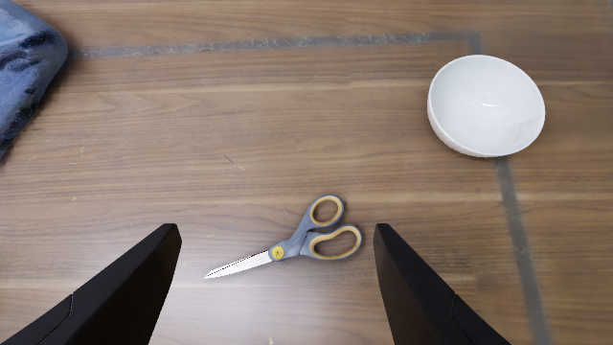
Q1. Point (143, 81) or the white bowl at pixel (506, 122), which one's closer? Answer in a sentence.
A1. The nearer to the camera, of the white bowl at pixel (506, 122) and point (143, 81), is the white bowl at pixel (506, 122).

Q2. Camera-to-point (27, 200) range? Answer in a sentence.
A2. In camera coordinates, point (27, 200) has a depth of 414 mm.

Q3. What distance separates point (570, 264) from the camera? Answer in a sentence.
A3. The camera sees point (570, 264) at a depth of 371 mm.

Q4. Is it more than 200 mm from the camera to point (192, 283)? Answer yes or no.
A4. Yes

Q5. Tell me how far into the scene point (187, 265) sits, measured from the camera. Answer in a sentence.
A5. From the lens, point (187, 265) is about 383 mm away.

